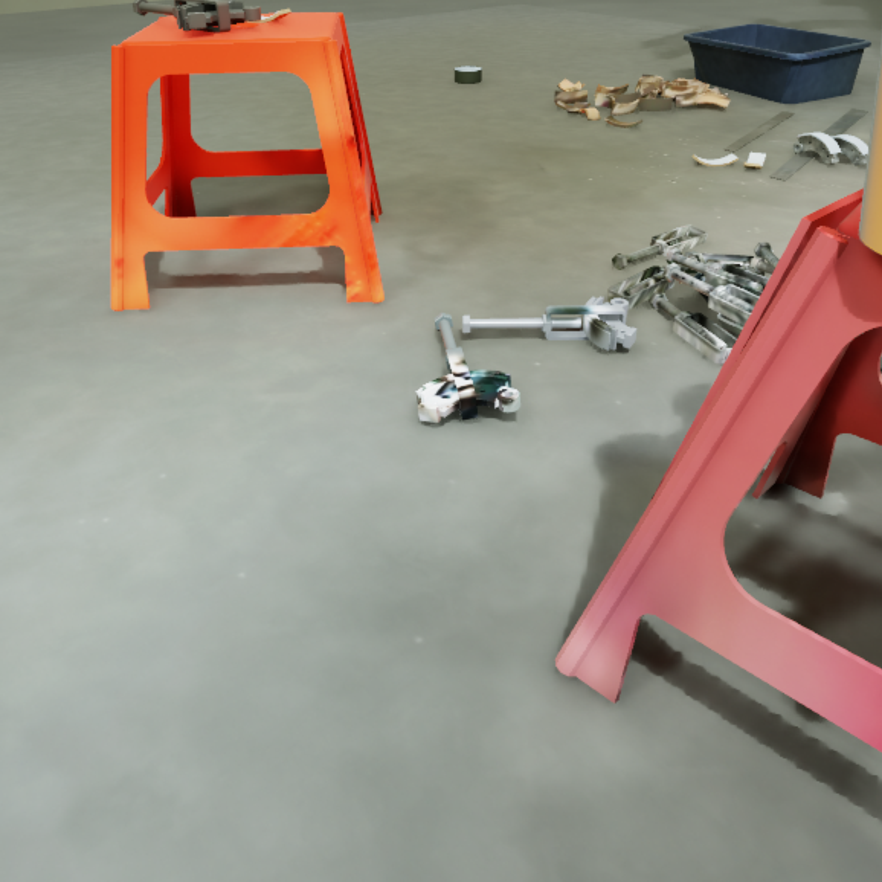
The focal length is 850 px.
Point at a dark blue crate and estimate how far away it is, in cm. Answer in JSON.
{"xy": [806, 70], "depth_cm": 158.3}
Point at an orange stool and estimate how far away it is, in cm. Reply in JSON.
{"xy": [281, 51], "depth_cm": 78.9}
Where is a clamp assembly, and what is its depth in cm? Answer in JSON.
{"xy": [460, 391], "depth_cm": 65.9}
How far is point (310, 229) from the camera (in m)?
0.845
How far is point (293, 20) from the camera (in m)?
0.899
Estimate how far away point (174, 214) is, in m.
1.092
